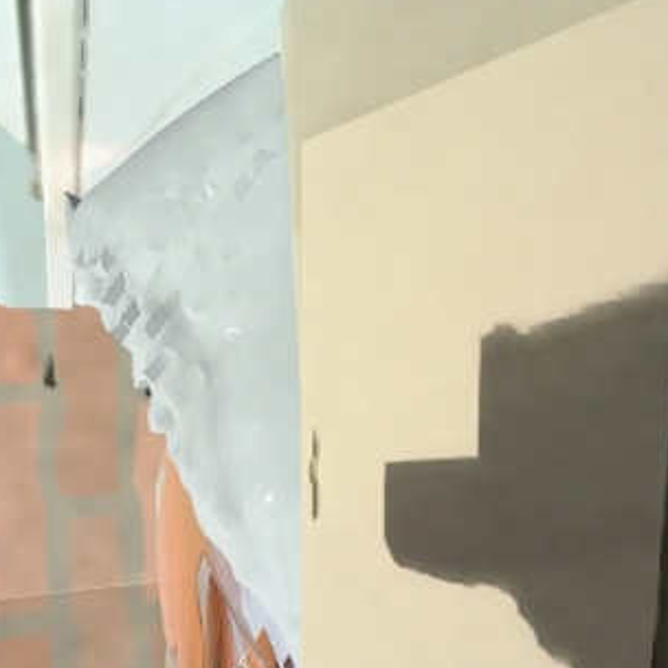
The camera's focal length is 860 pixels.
I'd like to know which is nearer the camera: the beige sheet near [418, 581] or the surface at [471, 442].
=> The surface at [471, 442], it seems.
Let me know whether the surface at [622, 16] is farther from the camera than 160 millimeters.
=> no
What depth does the camera see the surface at [589, 403] at? [mm]
=> Approximately 121 millimeters.
Work out how far the surface at [609, 7] is from the camera's viewpoint. [mm]
=> The depth is 121 millimeters.
Depth to the surface at [570, 223], please. [mm]
=> Approximately 125 millimeters.
i need the depth for the surface at [596, 497]
[mm]
=> I'd estimate 119 millimeters.
How far is the beige sheet near [418, 581] located from the surface at [596, 497]? [mm]
=> 69 millimeters or so.
Where along the depth axis is the surface at [647, 266], counting from the camera? [mm]
=> I'd estimate 109 millimeters.
